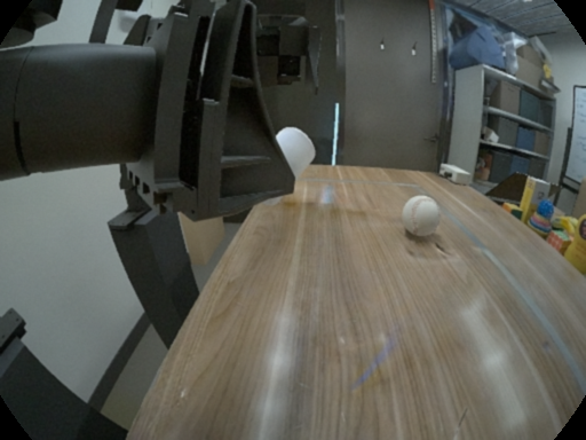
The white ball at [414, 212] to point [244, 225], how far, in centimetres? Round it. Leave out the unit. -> 31
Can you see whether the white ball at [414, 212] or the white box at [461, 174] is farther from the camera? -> white box
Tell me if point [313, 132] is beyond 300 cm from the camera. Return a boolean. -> False
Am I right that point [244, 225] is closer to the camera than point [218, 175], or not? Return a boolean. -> False
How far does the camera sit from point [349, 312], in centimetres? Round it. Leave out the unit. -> 24
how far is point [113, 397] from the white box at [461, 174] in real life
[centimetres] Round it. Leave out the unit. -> 182
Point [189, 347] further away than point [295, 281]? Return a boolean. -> False
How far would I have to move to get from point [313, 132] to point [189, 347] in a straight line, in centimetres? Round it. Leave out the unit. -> 194
